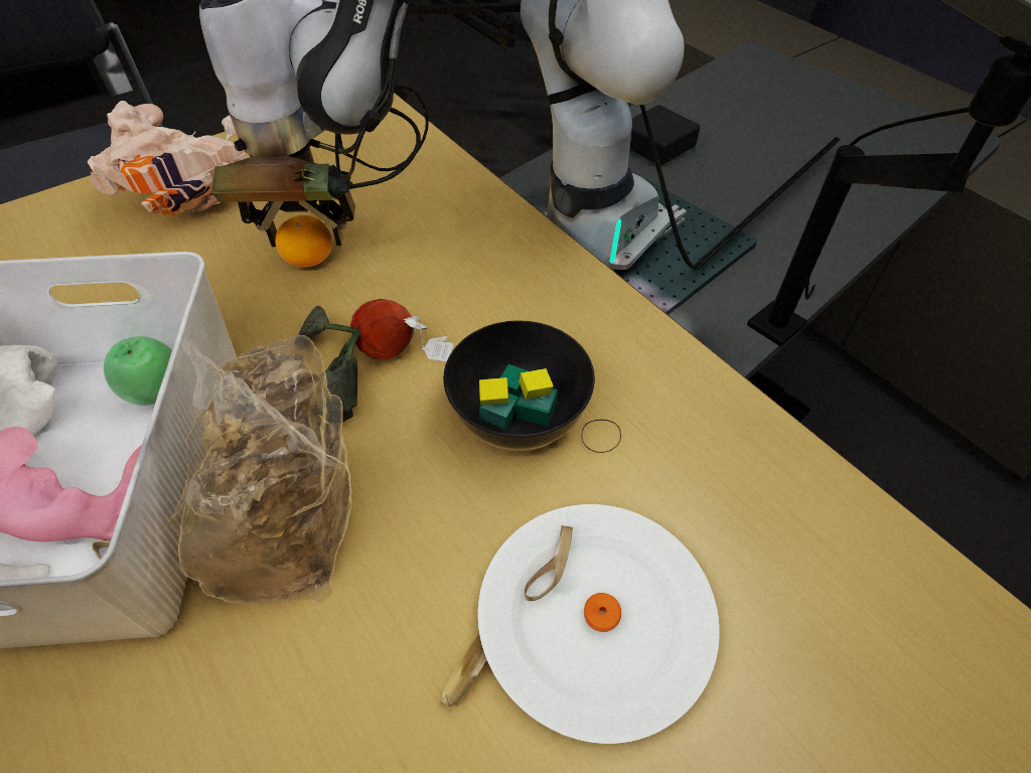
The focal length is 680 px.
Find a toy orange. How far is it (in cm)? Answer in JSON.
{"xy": [296, 233], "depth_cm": 93.2}
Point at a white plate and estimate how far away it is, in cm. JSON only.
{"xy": [567, 655], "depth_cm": 63.1}
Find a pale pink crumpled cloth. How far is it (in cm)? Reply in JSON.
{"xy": [133, 131], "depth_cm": 98.6}
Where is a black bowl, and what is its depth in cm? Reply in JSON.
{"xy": [562, 368], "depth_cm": 82.3}
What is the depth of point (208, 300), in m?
0.754
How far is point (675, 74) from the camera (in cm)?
79.8
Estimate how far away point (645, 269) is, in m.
1.122
